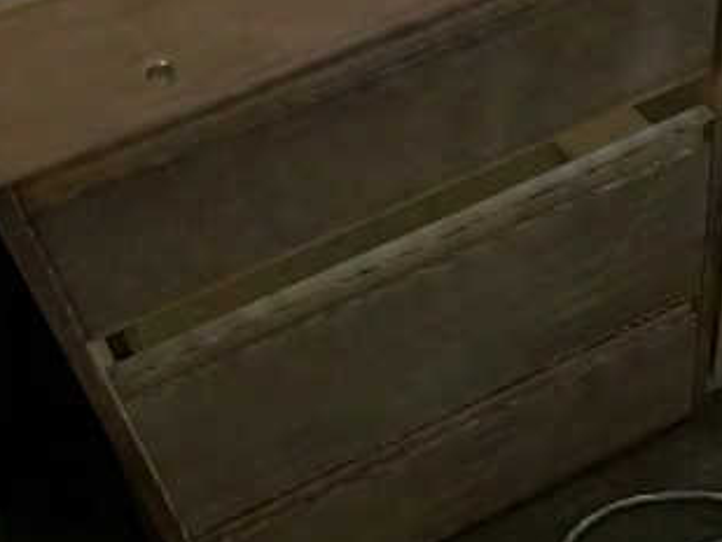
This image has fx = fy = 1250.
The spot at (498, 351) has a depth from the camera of 126 cm.
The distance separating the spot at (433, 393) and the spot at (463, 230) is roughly 20 cm.
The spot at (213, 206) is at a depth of 99 cm.
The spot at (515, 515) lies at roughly 147 cm from the camera.
